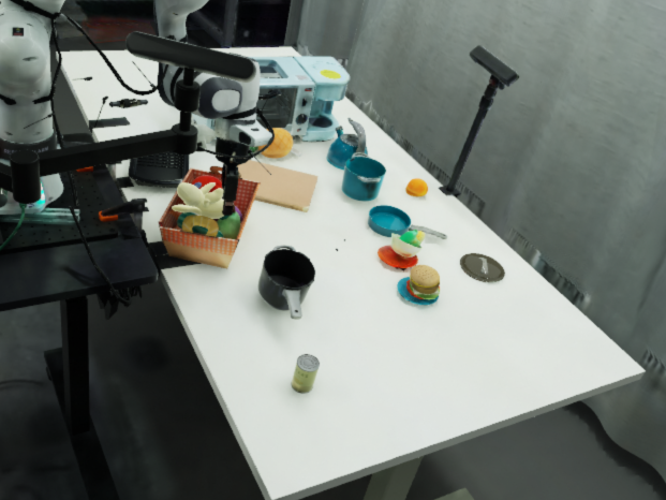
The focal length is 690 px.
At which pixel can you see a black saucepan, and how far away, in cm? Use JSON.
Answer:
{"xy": [285, 270], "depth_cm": 154.5}

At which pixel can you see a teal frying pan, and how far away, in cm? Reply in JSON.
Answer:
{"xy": [379, 216], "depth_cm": 185.7}

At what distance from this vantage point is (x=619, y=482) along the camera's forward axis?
2292mm

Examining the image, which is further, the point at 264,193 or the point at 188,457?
the point at 188,457

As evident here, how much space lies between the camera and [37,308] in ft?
7.852

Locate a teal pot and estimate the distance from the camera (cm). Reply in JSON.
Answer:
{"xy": [363, 187], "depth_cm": 187.0}

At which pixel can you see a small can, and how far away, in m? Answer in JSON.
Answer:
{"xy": [309, 364], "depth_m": 1.289}

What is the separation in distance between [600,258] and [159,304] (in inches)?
60.35

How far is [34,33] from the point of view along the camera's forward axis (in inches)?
46.80

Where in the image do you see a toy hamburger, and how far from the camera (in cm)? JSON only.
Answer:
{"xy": [429, 280], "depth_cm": 156.8}

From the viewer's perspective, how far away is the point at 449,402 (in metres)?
1.366

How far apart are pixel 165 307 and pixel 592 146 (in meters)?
1.559

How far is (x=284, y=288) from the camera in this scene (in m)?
1.427

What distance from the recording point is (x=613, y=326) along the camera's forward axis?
2.264 meters

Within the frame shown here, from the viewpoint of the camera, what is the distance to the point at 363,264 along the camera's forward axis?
65.90 inches

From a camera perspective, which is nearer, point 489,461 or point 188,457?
point 188,457

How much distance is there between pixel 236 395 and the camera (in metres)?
1.275

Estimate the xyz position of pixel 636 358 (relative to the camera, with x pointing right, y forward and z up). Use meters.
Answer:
(0.954, 2.226, -0.342)

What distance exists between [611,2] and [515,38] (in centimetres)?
35.7

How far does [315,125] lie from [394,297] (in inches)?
30.00

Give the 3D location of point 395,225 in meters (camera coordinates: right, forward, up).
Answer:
(0.164, 1.834, 0.064)

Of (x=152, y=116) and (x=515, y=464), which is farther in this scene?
(x=515, y=464)
